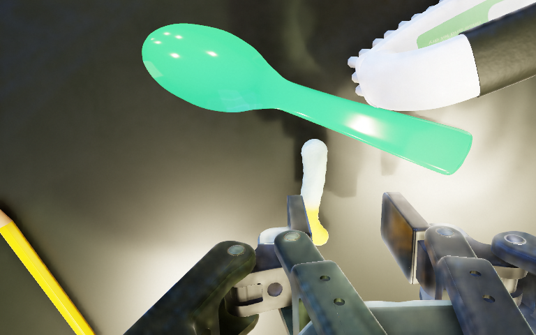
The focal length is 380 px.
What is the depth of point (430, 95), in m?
0.117
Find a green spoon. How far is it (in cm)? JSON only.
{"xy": [192, 49], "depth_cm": 16.3}
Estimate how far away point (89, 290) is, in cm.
20.5
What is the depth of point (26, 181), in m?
0.185
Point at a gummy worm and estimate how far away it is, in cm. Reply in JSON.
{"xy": [316, 174], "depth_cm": 17.6}
